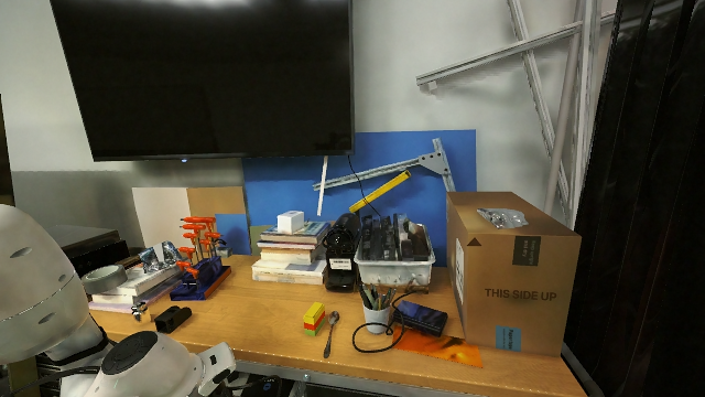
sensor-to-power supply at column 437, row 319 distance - 722 millimetres
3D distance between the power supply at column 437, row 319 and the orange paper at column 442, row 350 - 82 millimetres
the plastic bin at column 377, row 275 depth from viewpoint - 855 millimetres
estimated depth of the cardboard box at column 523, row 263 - 584 millimetres
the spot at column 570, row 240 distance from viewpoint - 551 millimetres
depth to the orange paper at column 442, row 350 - 656 millimetres
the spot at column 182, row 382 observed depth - 449 millimetres
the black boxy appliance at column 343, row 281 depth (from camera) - 904 millimetres
